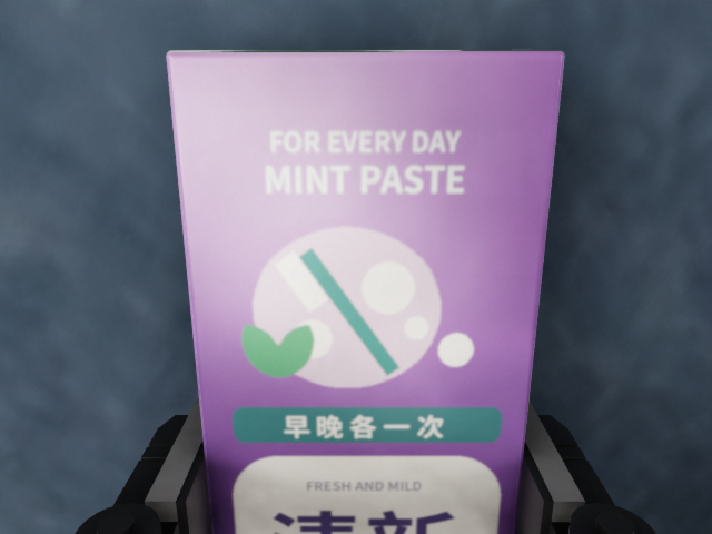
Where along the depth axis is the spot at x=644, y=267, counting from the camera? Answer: 5 in
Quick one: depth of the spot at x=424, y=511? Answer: 4 in
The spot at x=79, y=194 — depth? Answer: 5 in
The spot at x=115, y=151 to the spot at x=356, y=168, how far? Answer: 3 in
